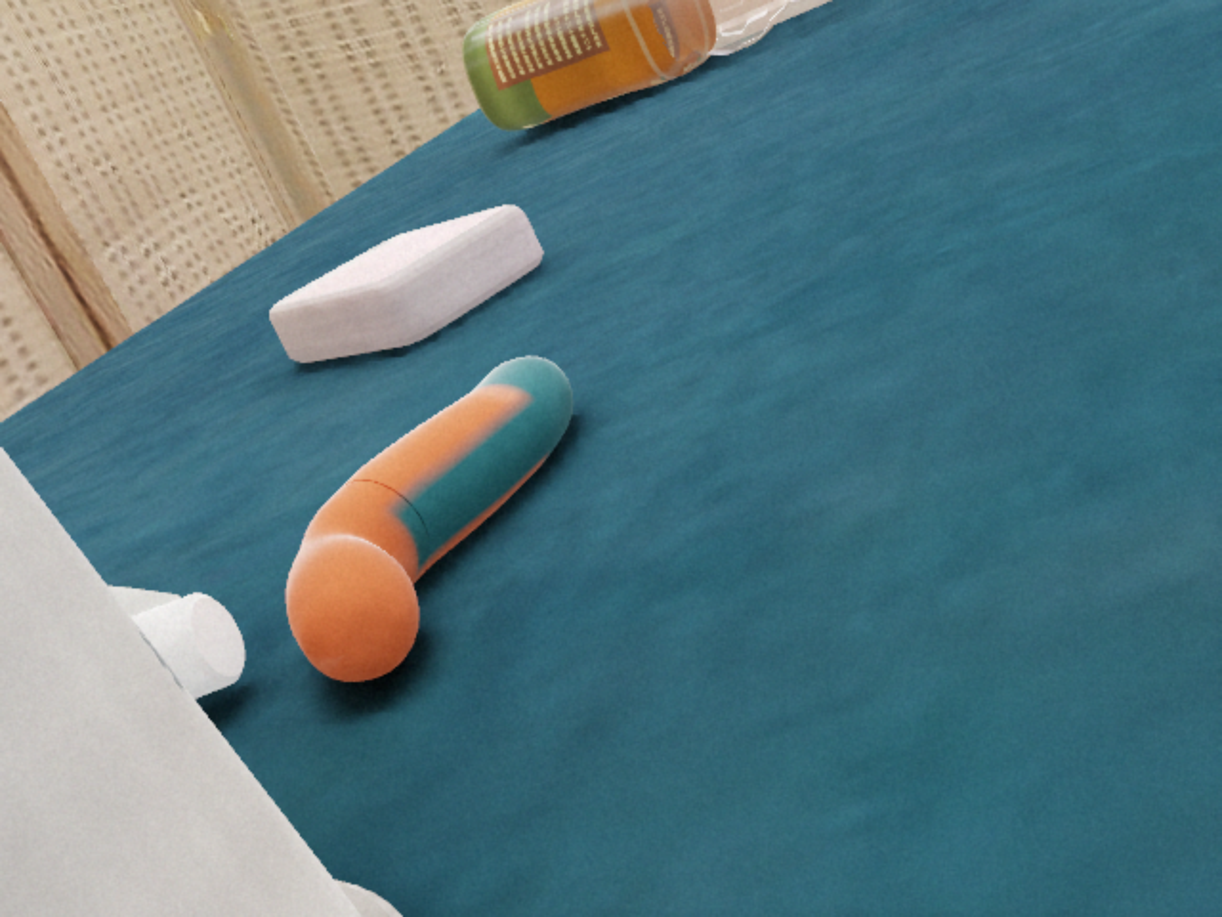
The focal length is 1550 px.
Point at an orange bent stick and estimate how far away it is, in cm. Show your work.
Position in the image: (485, 453)
Opposite edges: (437, 412), (507, 498)
Size in the image = sqrt((507 - 437)^2 + (498 - 412)^2) = 111 px
Actual size ≈ 1.8 cm
Distance from the camera = focal length * actual size / size in the image = 1550 * 1.8 / 111 = 25.1 cm
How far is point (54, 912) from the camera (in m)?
0.105
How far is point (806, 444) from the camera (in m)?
0.222
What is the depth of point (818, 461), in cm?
21.4
